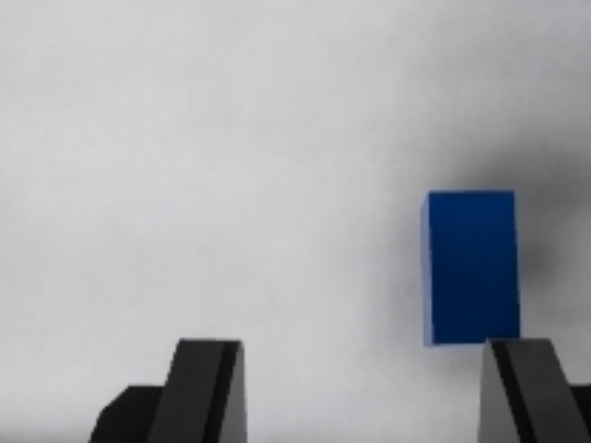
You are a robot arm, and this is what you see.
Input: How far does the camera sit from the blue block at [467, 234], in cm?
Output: About 15.1 cm
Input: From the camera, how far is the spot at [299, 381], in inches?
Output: About 6.9 in
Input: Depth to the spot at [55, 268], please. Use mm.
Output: About 180 mm
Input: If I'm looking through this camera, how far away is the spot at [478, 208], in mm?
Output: About 152 mm
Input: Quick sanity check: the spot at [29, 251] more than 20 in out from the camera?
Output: No
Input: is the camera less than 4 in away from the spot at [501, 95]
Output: No
